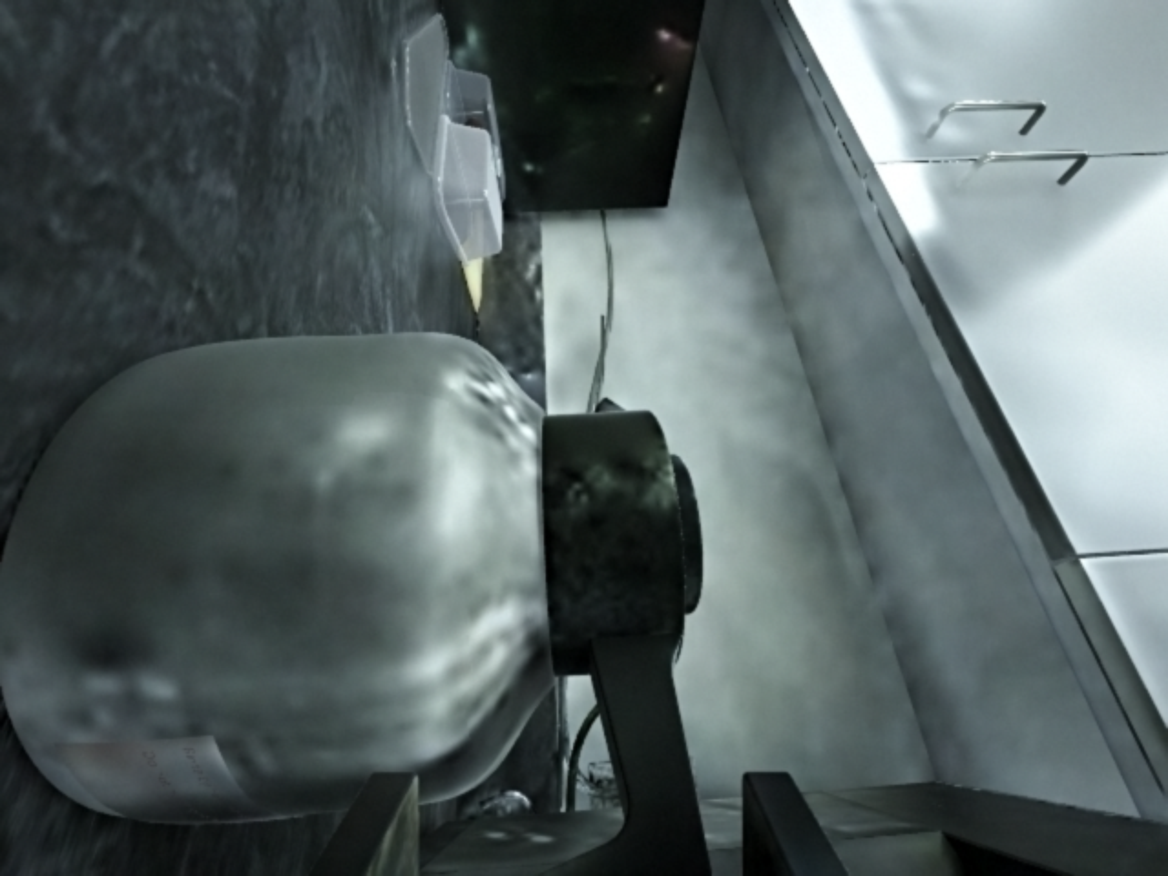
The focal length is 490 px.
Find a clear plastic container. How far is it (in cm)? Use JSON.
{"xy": [475, 143], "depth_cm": 58.9}
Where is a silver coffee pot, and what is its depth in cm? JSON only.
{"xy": [396, 521], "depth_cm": 11.5}
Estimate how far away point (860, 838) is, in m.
0.285
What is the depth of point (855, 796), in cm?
40.1
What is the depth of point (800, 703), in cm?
55.8
